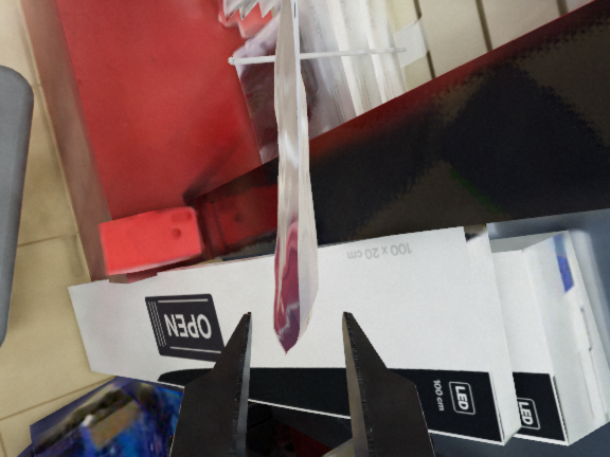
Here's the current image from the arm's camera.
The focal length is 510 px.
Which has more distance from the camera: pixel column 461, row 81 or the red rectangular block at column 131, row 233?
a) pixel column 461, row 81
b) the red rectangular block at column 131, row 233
b
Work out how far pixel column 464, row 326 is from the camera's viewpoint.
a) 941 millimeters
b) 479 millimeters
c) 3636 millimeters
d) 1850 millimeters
b
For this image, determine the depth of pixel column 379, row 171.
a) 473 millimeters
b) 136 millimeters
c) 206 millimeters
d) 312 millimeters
a
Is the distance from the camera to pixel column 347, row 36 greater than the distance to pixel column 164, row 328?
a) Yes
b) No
b
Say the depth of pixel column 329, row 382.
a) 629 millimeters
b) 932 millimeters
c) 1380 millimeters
a
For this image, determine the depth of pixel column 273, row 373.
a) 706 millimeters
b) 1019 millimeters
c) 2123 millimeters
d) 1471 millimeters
a
